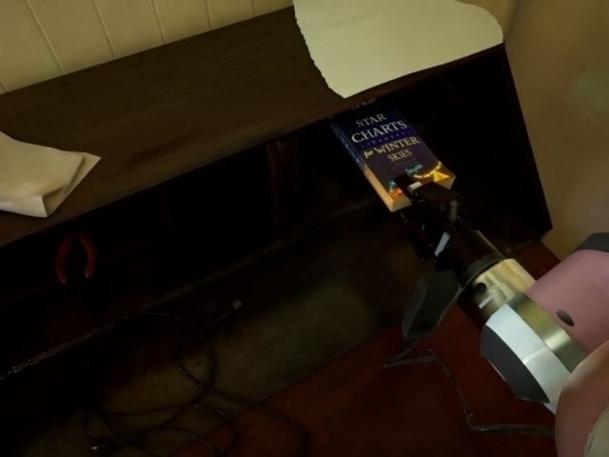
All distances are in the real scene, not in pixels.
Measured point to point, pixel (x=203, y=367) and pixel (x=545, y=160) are 112.2 centimetres apart.
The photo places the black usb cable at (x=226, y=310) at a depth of 72.8 centimetres.
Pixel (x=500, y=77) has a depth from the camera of 75.2 centimetres.
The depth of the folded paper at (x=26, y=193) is 53.3 centimetres.
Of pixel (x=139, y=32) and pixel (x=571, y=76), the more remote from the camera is pixel (x=571, y=76).
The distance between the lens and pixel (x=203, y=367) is 68.3 centimetres.
